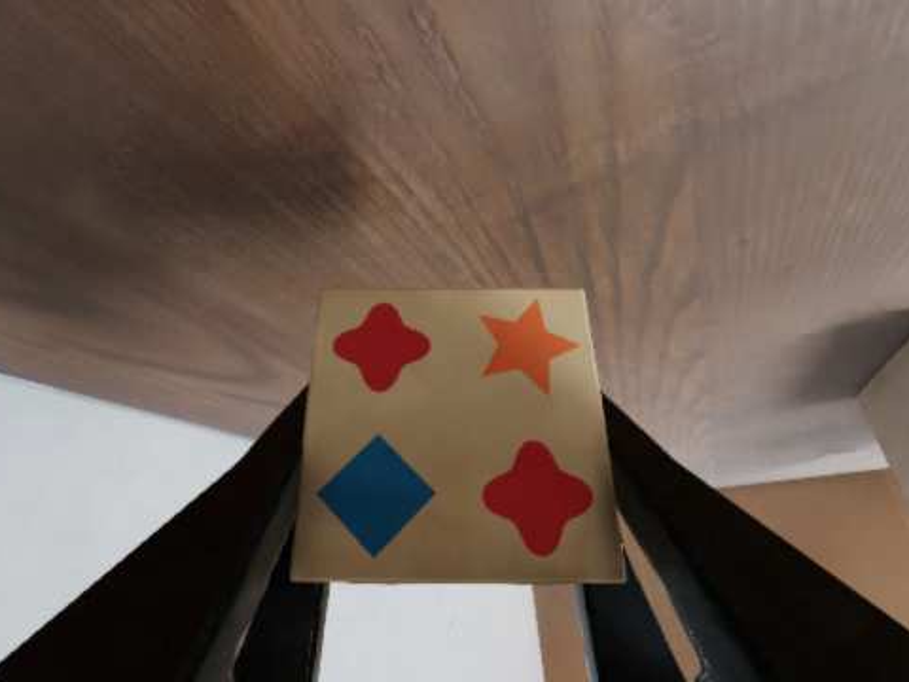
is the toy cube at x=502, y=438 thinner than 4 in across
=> Yep
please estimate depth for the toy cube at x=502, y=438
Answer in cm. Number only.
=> 7.9
